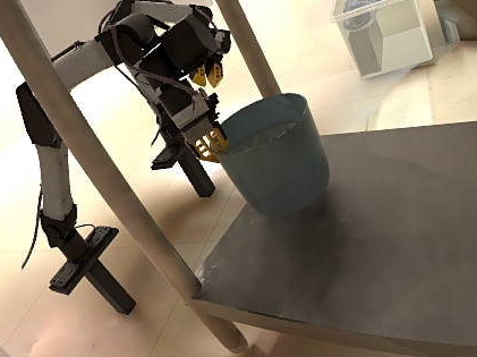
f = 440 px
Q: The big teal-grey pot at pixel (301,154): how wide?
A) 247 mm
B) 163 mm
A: B
